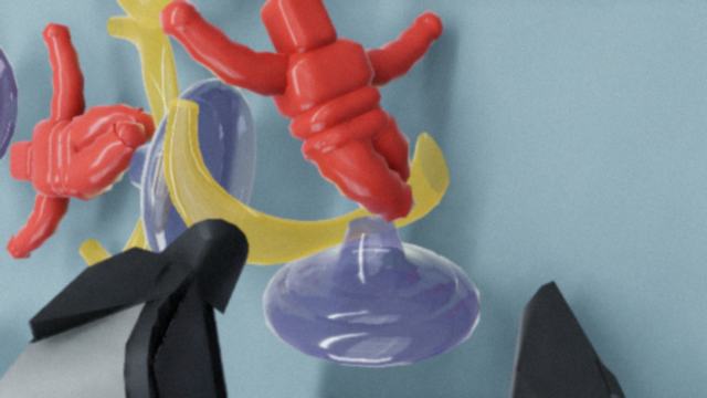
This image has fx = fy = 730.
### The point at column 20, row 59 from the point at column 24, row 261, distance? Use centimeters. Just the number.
5.0

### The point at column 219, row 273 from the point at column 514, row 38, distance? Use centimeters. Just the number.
7.1

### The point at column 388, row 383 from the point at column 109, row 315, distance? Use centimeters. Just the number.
7.4

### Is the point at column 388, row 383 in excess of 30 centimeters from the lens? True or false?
false

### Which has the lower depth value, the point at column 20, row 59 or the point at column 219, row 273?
point at column 219, row 273

